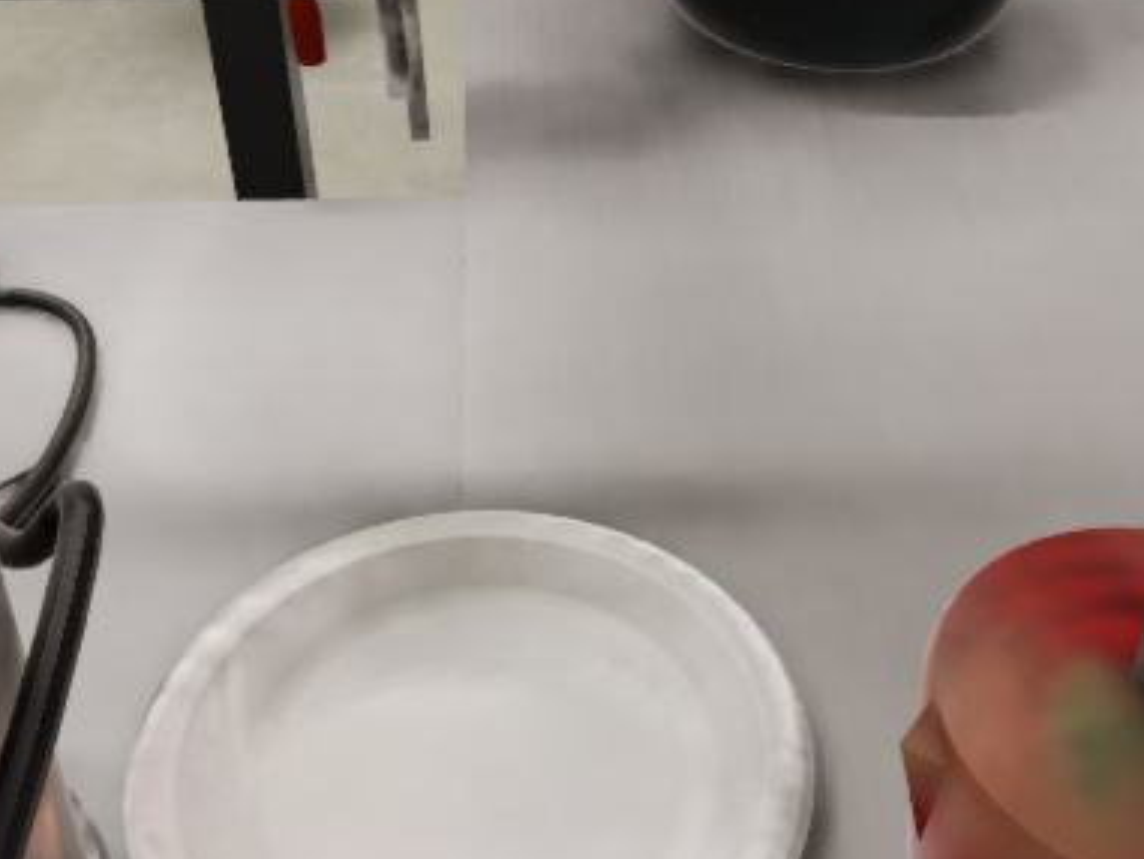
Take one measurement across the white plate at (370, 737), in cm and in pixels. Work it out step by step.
Actual size ~ 23.2 cm
Edges: (126, 792), (812, 792)
Size in pixels = 812 - 126 = 686 px
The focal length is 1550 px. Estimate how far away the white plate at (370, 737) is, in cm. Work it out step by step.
Depth = focal length * actual size / size in pixels = 1550 * 23.2 / 686 = 52.4 cm
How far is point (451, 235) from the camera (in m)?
0.81
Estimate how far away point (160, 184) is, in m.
2.53
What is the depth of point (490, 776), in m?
0.55
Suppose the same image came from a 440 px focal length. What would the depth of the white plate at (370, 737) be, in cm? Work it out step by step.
Depth = focal length * actual size / size in pixels = 440 * 23.2 / 686 = 14.9 cm
